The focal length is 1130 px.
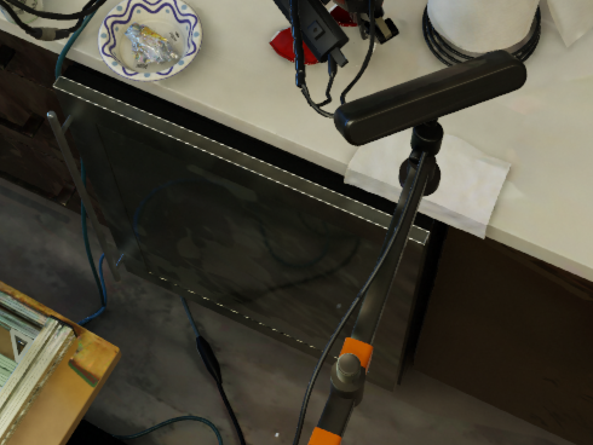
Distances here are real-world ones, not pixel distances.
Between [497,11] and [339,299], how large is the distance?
61.4 centimetres

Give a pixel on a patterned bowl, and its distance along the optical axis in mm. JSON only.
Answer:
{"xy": [173, 15], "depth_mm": 1628}

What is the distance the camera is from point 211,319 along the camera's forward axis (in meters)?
2.369

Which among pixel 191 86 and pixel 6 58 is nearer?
pixel 191 86

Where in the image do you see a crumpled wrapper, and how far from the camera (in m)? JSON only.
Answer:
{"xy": [159, 52], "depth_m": 1.592}

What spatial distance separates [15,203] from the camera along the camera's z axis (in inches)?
97.89

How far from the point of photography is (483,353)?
1963mm

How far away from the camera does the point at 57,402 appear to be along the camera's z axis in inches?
60.25

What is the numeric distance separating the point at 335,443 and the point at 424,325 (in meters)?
1.046

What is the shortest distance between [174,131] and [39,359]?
0.378 meters

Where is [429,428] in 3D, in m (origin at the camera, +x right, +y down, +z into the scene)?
(0.264, 0.411, 2.269)

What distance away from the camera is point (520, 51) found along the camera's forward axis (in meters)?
1.579

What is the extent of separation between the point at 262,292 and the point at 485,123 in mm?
633

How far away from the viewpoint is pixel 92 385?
154.1 cm

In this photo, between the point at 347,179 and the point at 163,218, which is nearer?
the point at 347,179

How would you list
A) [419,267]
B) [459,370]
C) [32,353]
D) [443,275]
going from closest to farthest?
[32,353] < [419,267] < [443,275] < [459,370]

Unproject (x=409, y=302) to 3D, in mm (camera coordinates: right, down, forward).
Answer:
(176, 125, 1761)

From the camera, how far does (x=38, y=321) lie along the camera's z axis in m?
1.540

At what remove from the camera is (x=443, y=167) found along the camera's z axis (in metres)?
1.534
